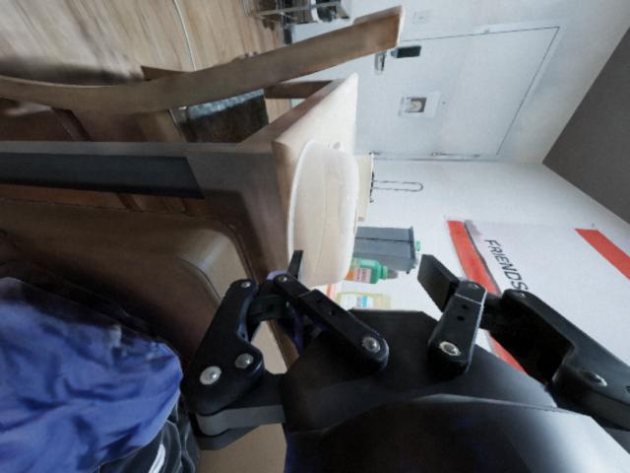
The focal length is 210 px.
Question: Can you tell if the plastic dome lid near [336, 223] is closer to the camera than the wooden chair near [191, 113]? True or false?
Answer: true

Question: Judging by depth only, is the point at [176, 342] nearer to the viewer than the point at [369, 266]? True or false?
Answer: true

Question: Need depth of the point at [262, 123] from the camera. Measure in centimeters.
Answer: 73.2 cm

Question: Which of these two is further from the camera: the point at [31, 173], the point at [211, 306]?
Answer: the point at [31, 173]

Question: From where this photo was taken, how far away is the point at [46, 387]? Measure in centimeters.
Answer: 19.9 cm

